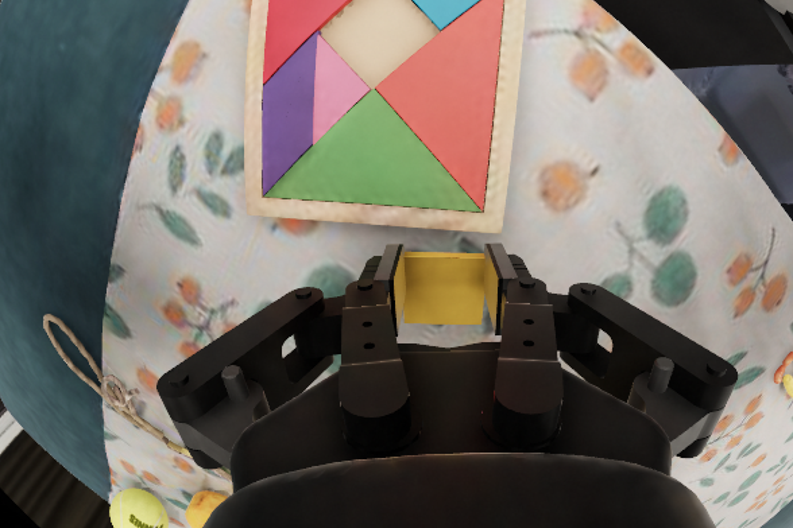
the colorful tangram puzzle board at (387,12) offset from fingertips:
24 mm left, 107 mm up, 25 mm forward
